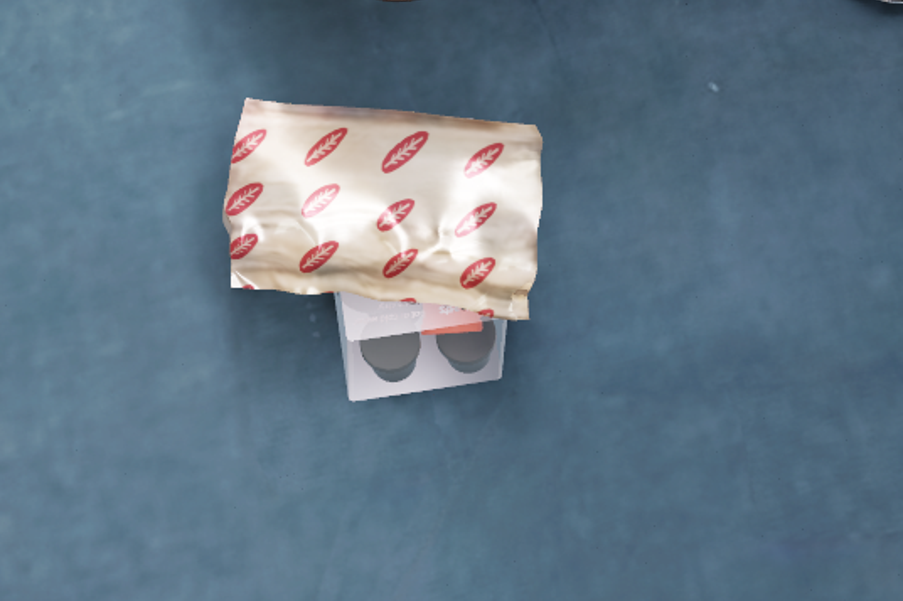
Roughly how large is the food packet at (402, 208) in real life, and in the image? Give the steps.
Physical span ≈ 14.8 cm
Endpoints: (227, 189), (537, 224)
Span in pixels = sqrt((537 - 227)^2 + (224 - 189)^2) = 312 px
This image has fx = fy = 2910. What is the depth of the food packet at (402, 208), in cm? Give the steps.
Depth = focal length * physical span / span in pixels = 2910 * 14.8 / 312 = 138.0 cm
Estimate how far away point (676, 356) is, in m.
1.46
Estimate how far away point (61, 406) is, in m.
1.45
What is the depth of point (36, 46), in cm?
154.0
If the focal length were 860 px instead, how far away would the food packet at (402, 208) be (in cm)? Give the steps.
Depth = focal length * physical span / span in pixels = 860 * 14.8 / 312 = 40.8 cm
